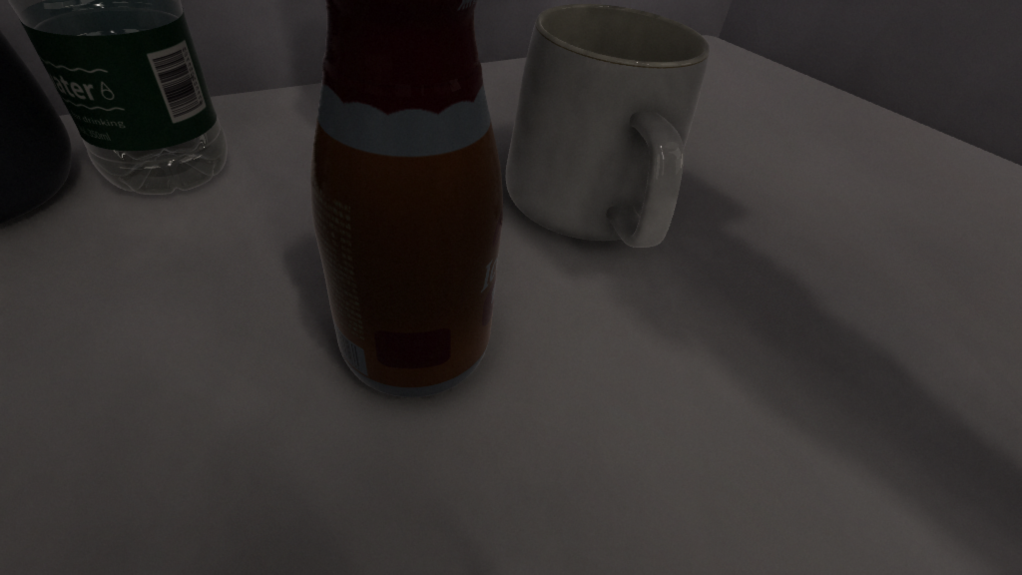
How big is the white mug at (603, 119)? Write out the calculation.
True span: about 12.5 cm
Edge pixels: (577, 238), (628, 7)
Span in pixels = sqrt((628 - 577)^2 + (238 - 7)^2) = 237 px
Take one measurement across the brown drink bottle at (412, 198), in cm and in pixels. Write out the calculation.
True span: about 5.3 cm
Edge pixels: (311, 198), (502, 198)
Span in pixels = 502 - 311 = 191 px
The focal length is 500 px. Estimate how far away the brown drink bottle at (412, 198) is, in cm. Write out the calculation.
Depth = focal length * true span / span in pixels = 500 * 5.3 / 191 = 13.9 cm
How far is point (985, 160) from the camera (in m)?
0.39
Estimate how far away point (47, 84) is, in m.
0.29
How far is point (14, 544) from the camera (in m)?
0.14
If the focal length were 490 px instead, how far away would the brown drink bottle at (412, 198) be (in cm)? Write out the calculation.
Depth = focal length * true span / span in pixels = 490 * 5.3 / 191 = 13.6 cm
